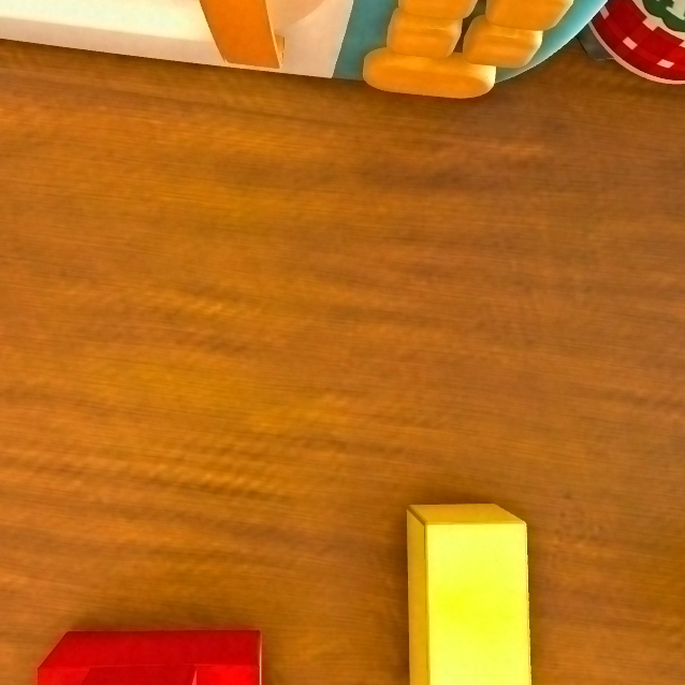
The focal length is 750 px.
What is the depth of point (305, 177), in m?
0.244
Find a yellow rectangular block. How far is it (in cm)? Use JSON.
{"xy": [457, 642], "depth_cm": 20.8}
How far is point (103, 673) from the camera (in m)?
0.199
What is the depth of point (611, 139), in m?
0.248
